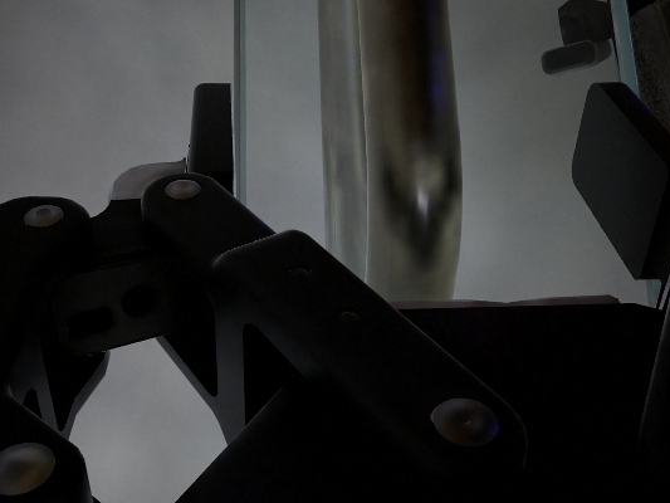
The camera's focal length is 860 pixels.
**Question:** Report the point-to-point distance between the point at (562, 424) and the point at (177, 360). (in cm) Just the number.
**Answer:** 6.0

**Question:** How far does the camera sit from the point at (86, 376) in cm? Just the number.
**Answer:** 12.1

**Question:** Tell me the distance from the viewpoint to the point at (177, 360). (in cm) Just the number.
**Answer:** 12.6

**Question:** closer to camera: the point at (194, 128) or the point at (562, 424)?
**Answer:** point at (562, 424)

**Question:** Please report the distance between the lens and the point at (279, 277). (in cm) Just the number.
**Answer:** 9.7

